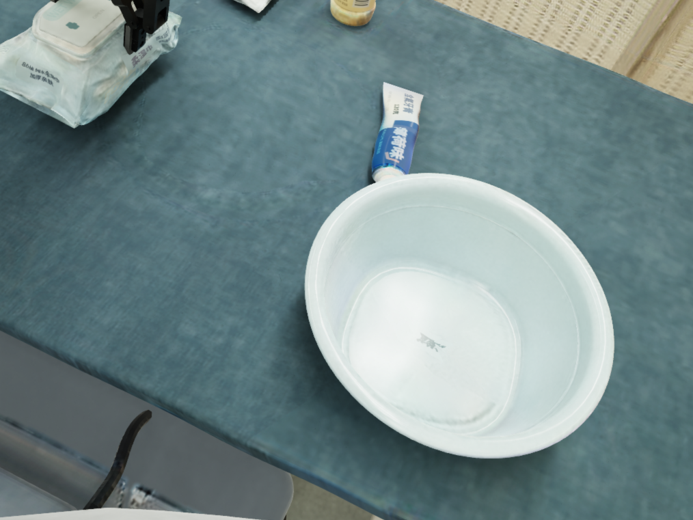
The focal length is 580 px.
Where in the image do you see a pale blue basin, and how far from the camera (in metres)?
(426, 325), 0.562 metres

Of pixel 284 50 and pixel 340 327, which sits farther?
pixel 284 50

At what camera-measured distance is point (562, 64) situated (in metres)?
0.85

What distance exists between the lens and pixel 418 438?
16.07 inches

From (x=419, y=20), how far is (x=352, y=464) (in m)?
0.64

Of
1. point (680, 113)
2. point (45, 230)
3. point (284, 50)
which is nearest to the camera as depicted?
point (45, 230)

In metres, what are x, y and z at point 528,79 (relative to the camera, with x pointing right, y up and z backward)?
(0.255, 0.252, -0.818)

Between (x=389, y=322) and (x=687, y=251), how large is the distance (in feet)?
1.27

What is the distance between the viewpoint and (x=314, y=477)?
47.7cm

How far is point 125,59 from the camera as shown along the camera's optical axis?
23.48 inches

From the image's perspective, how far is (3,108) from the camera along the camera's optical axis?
62.2cm

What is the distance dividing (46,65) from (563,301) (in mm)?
534

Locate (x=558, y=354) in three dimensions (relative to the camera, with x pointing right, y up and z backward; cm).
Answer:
(19.0, -8.5, -52.4)

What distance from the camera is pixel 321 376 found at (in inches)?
20.46

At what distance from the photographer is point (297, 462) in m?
0.48

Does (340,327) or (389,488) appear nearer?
(389,488)

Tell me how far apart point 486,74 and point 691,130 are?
11.85 inches

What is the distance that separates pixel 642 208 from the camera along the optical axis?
715 millimetres
